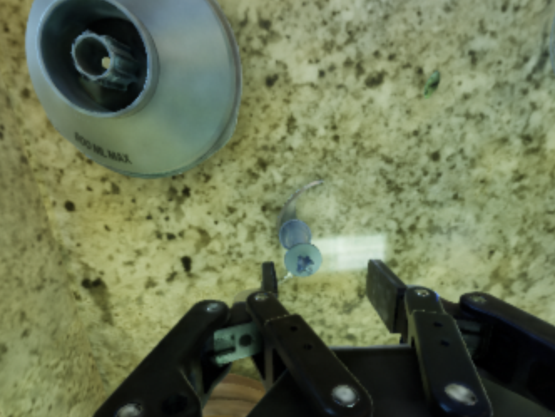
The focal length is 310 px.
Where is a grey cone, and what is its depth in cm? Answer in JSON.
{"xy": [129, 99], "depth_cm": 18.3}
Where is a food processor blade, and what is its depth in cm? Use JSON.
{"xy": [296, 248], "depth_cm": 21.9}
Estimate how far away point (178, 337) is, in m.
0.096
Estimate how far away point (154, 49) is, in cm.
15.8
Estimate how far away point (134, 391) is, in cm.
7.5
